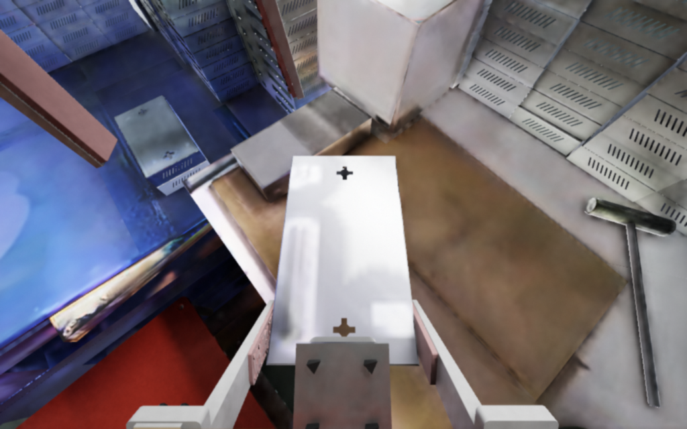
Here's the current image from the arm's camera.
Measured from the camera, the grey metal block near (277, 145) is 0.335 m away.
From the lens, pixel (150, 391) is about 0.518 m away.
The grey metal block near (277, 145) and pixel (150, 391) sit about 0.546 m from each other.
Relative to the camera, pixel (567, 137) sits at a depth of 0.359 m.
Pixel (672, 111) sits deeper in the scene than pixel (77, 105), by 0.140 m.
From the lens, pixel (241, 114) is about 0.564 m away.
The distance from the camera to pixel (236, 404) is 0.124 m.
